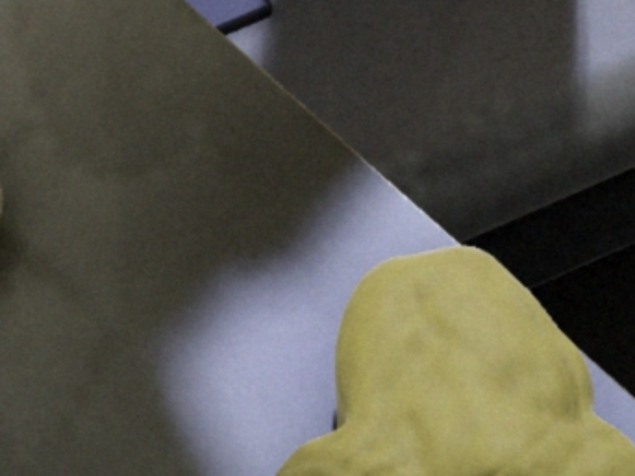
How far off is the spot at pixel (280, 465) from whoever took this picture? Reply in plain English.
About 1.37m.
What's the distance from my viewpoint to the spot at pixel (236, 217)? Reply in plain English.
The depth is 1.41m.
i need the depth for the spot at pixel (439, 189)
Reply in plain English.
The camera is 2.13m from the spot at pixel (439, 189).
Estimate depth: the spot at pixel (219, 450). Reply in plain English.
Estimated at 1.37m.
